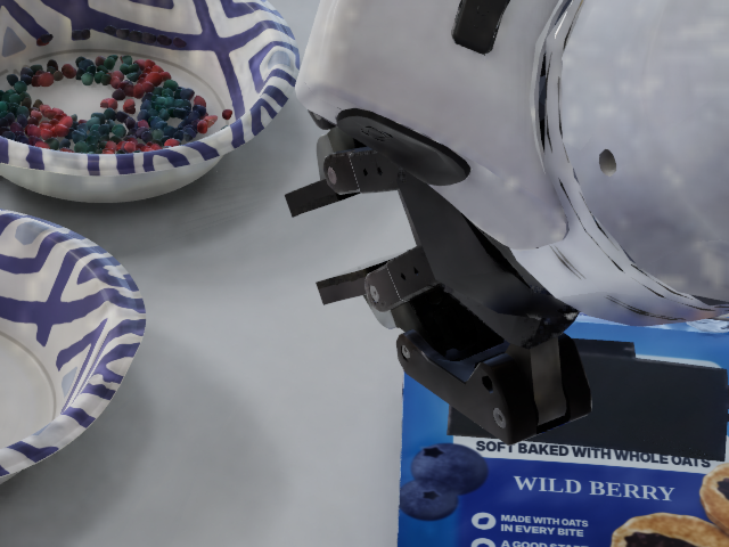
camera depth of the stones at column 49, row 131 (inches):
42.5
more remote of the point at column 379, row 263 and the point at column 308, row 302:
point at column 308, row 302
spatial distance the point at column 379, row 263 to the stones at column 49, row 131 (inches):
11.4
the point at column 604, row 479-to-point at column 9, row 27 depth gap (inches):
8.8
3D distance between the point at column 484, row 541 and the point at column 308, row 302 (inches):
7.0
the point at column 484, row 541-the point at column 186, row 307 closer to camera:
point at column 484, row 541
lens-to-point at column 76, row 108 distance (inches):
43.3
